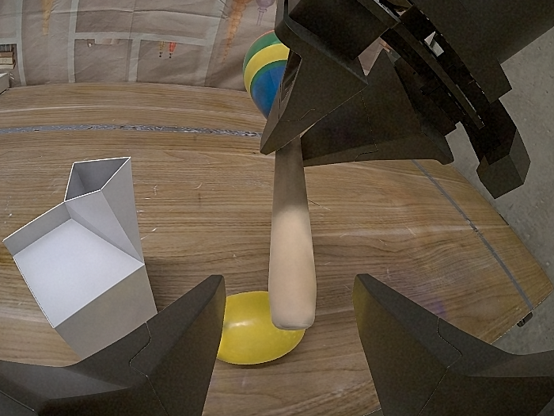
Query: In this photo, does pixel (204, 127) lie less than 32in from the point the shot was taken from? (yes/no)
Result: yes
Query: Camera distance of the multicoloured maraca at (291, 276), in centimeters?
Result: 9.0cm
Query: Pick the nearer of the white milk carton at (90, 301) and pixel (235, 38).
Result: the white milk carton at (90, 301)
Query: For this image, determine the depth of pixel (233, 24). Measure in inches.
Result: 22.5in
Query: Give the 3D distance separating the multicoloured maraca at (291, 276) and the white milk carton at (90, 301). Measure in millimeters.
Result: 130mm
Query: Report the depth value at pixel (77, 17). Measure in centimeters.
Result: 42.5cm
